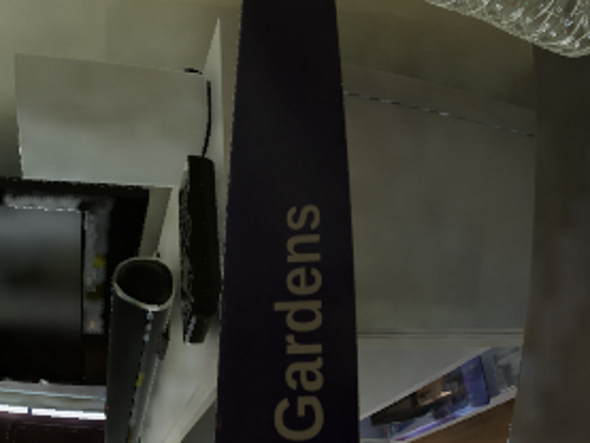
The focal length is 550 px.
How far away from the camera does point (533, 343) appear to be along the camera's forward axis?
29.0 centimetres

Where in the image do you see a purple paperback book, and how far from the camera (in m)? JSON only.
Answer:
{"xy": [292, 341], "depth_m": 0.098}

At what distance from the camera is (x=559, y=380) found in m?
0.26

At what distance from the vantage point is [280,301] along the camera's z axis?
0.10 m

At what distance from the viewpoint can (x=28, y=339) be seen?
1.03 meters

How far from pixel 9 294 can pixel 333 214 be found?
36.55 inches

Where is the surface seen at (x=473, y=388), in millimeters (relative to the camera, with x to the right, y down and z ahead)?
(275, 253, 781)

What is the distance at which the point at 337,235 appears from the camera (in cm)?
10.6

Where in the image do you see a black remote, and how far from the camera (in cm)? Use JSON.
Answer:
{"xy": [197, 320], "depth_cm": 38.7}

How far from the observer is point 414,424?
89.0 cm

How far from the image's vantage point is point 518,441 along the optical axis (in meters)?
0.28

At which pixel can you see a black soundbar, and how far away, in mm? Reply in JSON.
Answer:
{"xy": [137, 294], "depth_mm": 609}

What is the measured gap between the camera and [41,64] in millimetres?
488

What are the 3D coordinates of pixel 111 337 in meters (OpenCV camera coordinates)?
(-0.244, 0.155, 0.693)

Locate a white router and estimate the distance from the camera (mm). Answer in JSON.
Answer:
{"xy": [62, 124], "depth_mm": 467}
